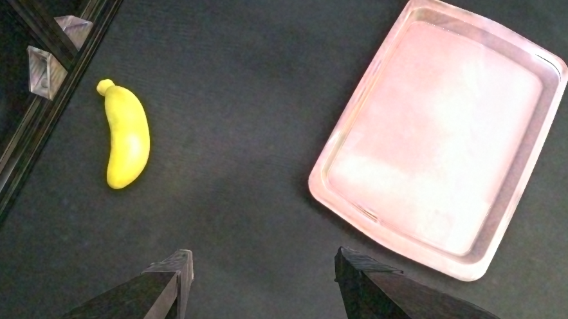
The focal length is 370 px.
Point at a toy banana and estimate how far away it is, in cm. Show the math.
Location: (123, 118)
Edges: (120, 86), (131, 182)
Apparent span = √((131 − 120)² + (182 − 86)²) = 97 px
Actual span ≈ 7.9 cm
Depth = focal length × actual span / apparent span = 370 × 7.9 / 97 = 30.1 cm
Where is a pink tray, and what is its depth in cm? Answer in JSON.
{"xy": [427, 91], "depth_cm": 32.4}
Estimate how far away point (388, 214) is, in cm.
29.9
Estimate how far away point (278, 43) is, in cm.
33.7
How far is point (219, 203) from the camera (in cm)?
30.3
